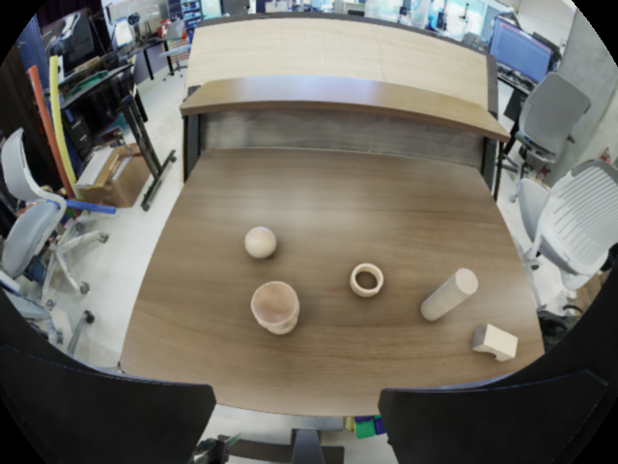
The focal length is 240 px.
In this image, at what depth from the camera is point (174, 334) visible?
25.4cm

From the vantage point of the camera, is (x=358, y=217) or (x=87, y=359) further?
(x=87, y=359)

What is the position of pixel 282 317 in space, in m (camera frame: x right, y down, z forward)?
(-0.028, 0.089, 0.239)

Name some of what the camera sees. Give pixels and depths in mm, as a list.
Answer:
- wooden ring (358, 289): 282 mm
- wooden arch block (502, 349): 209 mm
- wooden sphere (264, 239): 294 mm
- wooden goblet (271, 315): 242 mm
- wooden cylinder (464, 276): 207 mm

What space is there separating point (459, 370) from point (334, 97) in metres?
0.43

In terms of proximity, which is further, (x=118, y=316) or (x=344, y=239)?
(x=118, y=316)

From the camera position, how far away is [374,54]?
1.338 feet

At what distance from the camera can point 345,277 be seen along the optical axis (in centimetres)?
30.7

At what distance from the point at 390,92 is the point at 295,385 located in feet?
1.57

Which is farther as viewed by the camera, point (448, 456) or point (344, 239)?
point (344, 239)

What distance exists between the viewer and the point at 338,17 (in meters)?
0.39

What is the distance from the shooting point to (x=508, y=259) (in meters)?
0.32

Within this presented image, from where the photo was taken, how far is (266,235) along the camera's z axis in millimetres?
298

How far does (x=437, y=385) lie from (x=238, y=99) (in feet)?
1.64

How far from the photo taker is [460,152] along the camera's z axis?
455 millimetres

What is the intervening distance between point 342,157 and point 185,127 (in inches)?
12.27

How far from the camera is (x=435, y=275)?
0.31 m

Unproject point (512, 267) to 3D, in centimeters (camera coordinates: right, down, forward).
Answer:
(35.0, 6.1, 30.9)
